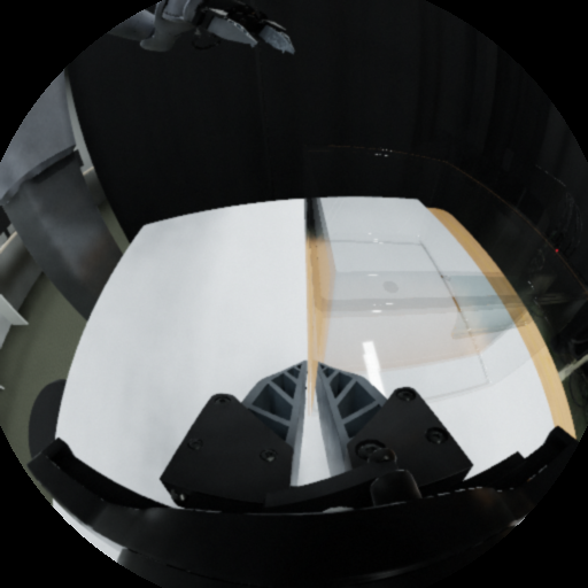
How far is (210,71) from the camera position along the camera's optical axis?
69.2cm

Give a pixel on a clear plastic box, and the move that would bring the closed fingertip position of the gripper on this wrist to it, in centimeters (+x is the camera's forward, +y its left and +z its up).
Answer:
(470, 302), offset (-7.2, -3.4, 3.5)

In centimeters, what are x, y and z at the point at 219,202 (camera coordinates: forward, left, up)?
(136.0, 50.2, 61.9)

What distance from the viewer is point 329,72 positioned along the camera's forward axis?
758mm

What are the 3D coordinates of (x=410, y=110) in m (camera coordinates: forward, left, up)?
(0.794, -0.634, 0.997)

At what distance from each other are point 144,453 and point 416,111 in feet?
4.993

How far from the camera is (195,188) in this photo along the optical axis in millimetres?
1245

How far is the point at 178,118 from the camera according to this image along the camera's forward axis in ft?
2.851

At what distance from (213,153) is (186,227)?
113.7cm

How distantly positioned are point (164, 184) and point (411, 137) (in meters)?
1.560

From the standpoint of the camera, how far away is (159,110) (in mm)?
804

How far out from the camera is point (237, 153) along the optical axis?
3.676 feet

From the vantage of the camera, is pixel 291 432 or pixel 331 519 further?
pixel 291 432

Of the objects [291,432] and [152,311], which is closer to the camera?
[291,432]

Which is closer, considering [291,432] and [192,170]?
[291,432]

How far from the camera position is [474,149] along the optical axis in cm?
72.9

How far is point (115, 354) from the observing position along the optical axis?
0.164 metres

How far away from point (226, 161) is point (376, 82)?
100.9 cm
